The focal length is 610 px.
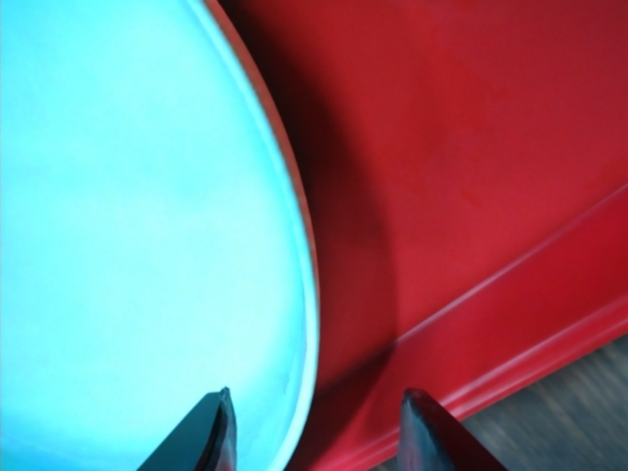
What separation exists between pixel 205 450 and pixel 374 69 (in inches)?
2.68

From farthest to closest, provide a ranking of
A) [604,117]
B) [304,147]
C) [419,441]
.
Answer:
[304,147] → [604,117] → [419,441]

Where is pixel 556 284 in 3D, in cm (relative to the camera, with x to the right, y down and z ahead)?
(4.1, 0.8, 10.5)

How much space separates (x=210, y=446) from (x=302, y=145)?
0.062m

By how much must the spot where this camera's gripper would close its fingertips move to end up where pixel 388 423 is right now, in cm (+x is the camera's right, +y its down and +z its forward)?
(1.4, 0.9, 2.7)

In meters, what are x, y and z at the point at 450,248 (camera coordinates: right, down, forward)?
(0.026, 0.003, 0.117)

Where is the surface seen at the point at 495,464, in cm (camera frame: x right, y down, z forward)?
(2.0, 2.6, 6.9)

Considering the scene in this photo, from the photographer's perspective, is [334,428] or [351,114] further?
[334,428]

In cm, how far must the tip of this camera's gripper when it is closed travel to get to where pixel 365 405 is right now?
3.7

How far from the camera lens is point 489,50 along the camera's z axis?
99 millimetres

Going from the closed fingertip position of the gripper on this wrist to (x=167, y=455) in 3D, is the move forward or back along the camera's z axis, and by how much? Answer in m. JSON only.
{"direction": "back", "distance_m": 0.025}

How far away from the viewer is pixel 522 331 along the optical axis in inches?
4.18

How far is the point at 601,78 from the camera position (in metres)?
0.095

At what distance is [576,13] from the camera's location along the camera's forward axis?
0.304ft

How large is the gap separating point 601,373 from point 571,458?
2.4cm

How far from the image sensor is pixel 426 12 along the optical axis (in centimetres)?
10.0

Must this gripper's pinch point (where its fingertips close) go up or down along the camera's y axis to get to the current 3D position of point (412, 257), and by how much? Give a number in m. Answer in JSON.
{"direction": "up", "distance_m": 0.024}

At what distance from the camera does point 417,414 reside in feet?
0.257

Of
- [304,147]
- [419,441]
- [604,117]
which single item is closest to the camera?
[419,441]

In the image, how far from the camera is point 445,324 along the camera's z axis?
0.400 ft

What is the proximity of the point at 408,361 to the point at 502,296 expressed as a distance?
2.5 centimetres

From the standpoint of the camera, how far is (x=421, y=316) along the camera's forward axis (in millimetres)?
126

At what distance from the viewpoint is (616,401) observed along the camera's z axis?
123 millimetres

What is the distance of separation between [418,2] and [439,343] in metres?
0.063

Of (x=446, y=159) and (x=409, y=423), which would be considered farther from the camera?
(x=446, y=159)

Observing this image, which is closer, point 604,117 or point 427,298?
point 604,117
